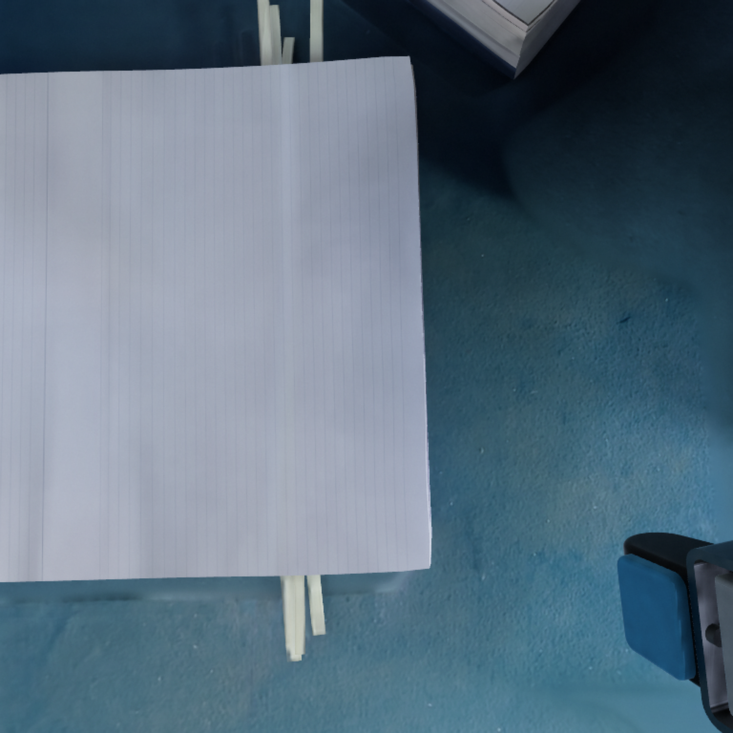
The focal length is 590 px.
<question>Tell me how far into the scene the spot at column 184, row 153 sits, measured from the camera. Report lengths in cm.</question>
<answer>47.4</answer>
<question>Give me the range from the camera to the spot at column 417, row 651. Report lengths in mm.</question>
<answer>537</answer>
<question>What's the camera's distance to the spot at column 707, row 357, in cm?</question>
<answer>55.2</answer>
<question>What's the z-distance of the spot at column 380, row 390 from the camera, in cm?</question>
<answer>45.9</answer>
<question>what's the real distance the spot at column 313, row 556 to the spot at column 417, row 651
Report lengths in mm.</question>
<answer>166</answer>
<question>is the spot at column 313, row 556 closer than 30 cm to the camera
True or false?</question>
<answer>False</answer>
